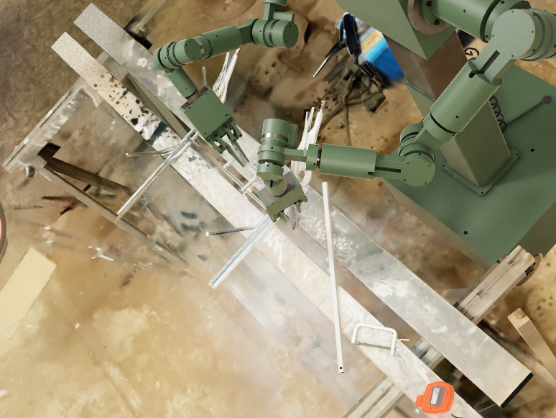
Question: Checking: how far is the silver locking pliers at (x=222, y=80) from my camera right now, in m? Round it. Leave out the unit.
Answer: 2.3

Question: Checking: how far is the red tape measure at (x=437, y=398) from my camera right now, in m? Round it. Leave out the unit.
Answer: 1.7

Question: Checking: how far is the point at (x=444, y=111) from my camera right now, in m? Round it. Leave out the unit.
Answer: 1.5

Question: Checking: how far is the grey metal bar at (x=330, y=234) from my camera right now, in m? Round it. Leave out the unit.
Answer: 2.0

